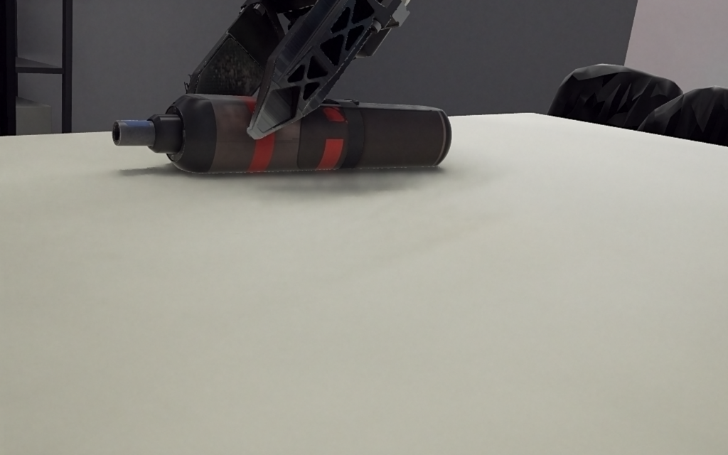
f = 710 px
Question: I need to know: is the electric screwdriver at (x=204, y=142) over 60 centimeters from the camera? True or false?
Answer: False

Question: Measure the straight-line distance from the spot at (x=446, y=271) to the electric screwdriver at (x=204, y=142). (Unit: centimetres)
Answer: 13.0 centimeters

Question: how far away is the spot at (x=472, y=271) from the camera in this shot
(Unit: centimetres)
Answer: 22.2 centimeters

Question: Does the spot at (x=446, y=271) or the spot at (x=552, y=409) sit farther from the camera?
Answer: The spot at (x=446, y=271)

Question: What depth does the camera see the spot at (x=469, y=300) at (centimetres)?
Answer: 19.7 centimeters

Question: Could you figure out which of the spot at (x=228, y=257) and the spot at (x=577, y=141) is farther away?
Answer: The spot at (x=577, y=141)

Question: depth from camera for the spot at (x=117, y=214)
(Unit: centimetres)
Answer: 23.6 centimeters

